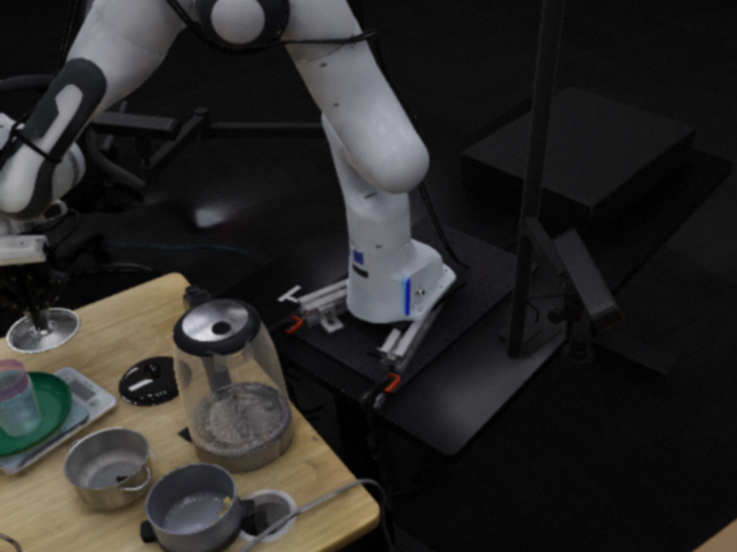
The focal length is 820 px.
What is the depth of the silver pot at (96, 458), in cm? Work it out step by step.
Real size ≈ 12.7 cm
Opposite edges: (70, 481), (150, 454)
Size in the image = sqrt((150 - 70)^2 + (481 - 454)^2) = 84 px
Depth = focal length * real size / size in the image = 820 * 12.7 / 84 = 124.0 cm
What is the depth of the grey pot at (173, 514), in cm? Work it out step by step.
Real size ≈ 13.4 cm
Opposite edges: (159, 547), (231, 475)
Size in the image = sqrt((231 - 159)^2 + (547 - 475)^2) = 102 px
Depth = focal length * real size / size in the image = 820 * 13.4 / 102 = 107.7 cm
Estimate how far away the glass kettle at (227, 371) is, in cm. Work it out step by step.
Real size ≈ 27.5 cm
Opposite edges: (207, 291), (252, 471)
Size in the image = sqrt((252 - 207)^2 + (471 - 291)^2) = 186 px
Depth = focal length * real size / size in the image = 820 * 27.5 / 186 = 121.2 cm
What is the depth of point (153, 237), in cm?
322.2
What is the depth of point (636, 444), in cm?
228.4
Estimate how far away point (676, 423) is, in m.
2.34
